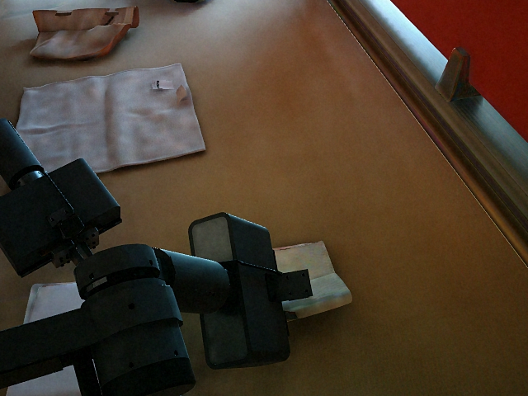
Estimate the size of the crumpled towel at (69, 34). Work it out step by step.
Actual span ≈ 19.7 cm
Opposite edges: (37, 36), (126, 32)
Span in pixels = sqrt((126 - 37)^2 + (36 - 32)^2) = 89 px
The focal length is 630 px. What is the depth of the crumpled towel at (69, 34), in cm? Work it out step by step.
Depth = focal length * actual span / span in pixels = 630 * 19.7 / 89 = 139.4 cm
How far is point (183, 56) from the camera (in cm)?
125.6
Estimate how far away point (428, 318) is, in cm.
72.5
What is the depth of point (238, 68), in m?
1.202
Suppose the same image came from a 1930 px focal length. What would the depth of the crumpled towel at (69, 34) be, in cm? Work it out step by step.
Depth = focal length * actual span / span in pixels = 1930 * 19.7 / 89 = 427.2 cm
